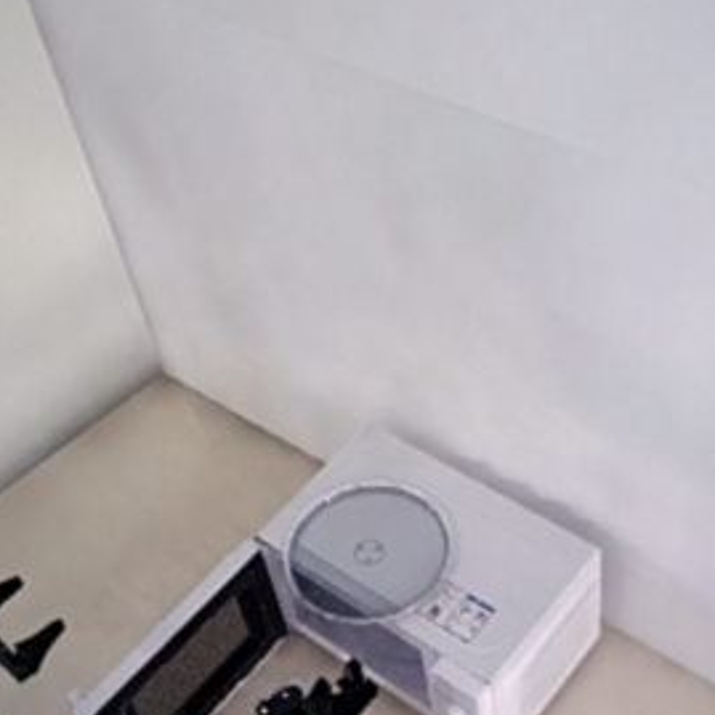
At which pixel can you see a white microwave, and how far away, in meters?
(532, 617), 1.660 meters

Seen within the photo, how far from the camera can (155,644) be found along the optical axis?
1714 millimetres

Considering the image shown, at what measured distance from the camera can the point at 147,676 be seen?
1715 millimetres

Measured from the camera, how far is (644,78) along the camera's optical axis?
1.204 metres

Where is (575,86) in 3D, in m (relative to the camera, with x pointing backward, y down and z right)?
(-1.270, -0.278, 0.224)

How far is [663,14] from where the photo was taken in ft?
3.750

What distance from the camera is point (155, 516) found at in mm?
2211

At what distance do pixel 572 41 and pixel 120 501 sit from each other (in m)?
1.331

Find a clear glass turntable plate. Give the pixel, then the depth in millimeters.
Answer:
(376, 546), 1773 millimeters

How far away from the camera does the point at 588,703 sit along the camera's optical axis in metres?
1.836

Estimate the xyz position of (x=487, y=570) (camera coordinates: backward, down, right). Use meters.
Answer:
(-1.724, 0.301, 0.184)

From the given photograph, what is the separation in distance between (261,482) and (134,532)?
0.791 feet

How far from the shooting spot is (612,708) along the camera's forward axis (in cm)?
182.4

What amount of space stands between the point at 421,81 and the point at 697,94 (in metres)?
0.361

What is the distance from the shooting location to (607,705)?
1.828m
